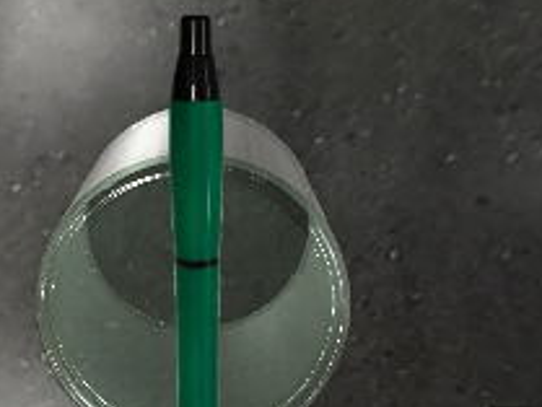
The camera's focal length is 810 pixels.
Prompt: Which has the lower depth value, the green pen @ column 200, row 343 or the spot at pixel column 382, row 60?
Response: green pen @ column 200, row 343

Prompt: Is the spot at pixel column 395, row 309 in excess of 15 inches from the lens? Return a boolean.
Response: false

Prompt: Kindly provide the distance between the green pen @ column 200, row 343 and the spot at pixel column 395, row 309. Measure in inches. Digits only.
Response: 5.0

